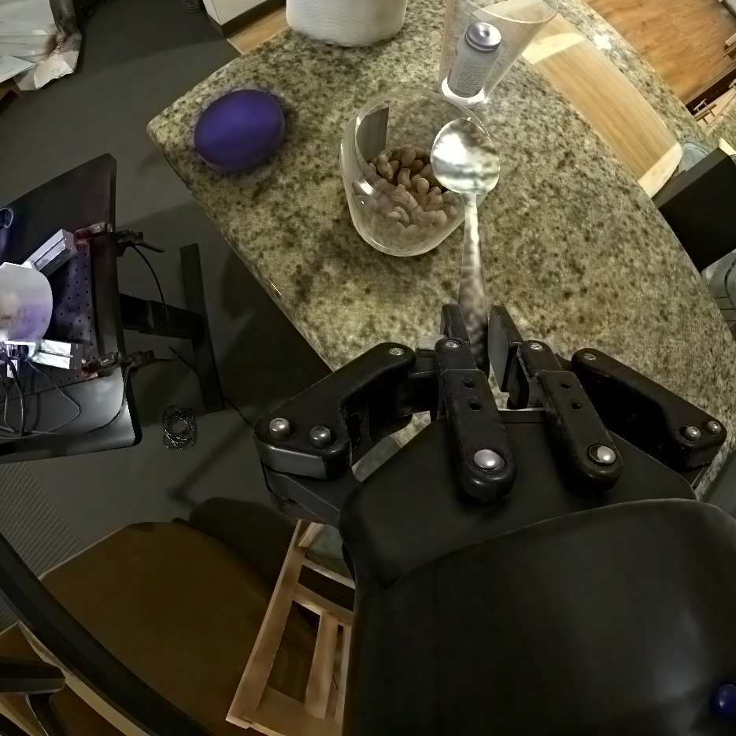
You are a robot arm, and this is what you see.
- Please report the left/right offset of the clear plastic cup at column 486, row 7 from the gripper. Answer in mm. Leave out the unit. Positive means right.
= 60
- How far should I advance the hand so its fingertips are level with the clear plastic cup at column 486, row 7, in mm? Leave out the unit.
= 317
